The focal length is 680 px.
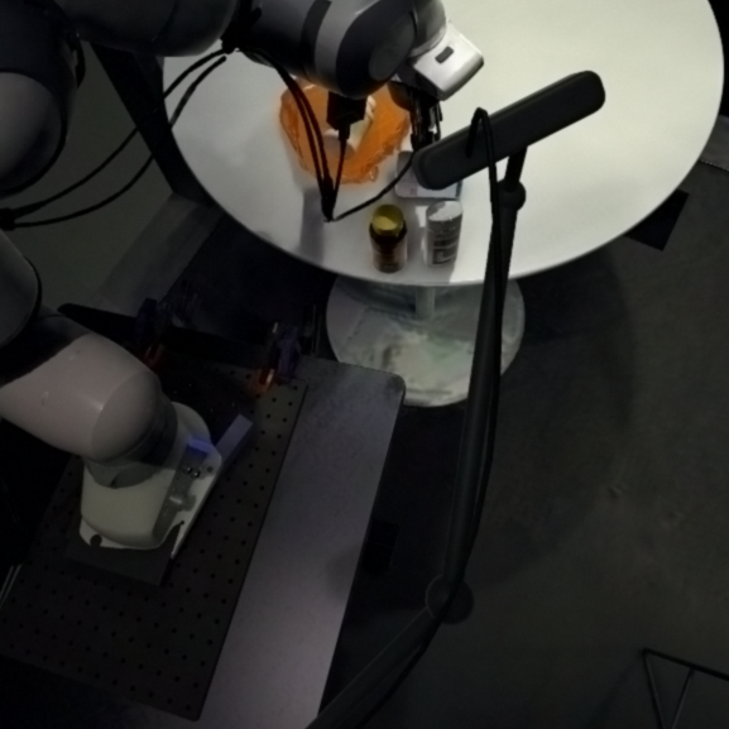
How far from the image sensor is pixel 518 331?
6.706 ft

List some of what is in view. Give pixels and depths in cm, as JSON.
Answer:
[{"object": "shampoo bottle", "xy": [439, 257], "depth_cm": 92.6}, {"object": "dark bottle", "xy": [389, 257], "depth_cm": 90.9}]

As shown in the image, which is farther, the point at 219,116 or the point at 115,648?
the point at 219,116

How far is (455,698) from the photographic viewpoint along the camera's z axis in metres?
1.71

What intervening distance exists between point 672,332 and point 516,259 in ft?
4.16

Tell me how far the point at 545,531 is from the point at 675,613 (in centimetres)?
36.0

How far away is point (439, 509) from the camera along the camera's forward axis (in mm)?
1881

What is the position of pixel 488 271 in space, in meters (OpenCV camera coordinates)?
(0.116, -0.088, 0.640)

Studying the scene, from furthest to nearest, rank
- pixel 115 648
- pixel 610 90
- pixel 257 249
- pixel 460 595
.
pixel 257 249, pixel 610 90, pixel 115 648, pixel 460 595

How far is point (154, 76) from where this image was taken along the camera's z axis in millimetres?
1779

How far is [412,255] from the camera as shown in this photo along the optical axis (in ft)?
3.17

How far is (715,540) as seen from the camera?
5.891 ft

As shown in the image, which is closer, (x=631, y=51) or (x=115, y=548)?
(x=115, y=548)

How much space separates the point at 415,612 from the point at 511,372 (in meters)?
0.72

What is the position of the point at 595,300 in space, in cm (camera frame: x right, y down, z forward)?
(69.9, -19.6, 207.3)

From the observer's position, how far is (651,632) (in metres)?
1.73

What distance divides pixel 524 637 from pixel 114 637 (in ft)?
3.83

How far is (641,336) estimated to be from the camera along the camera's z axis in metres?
2.02
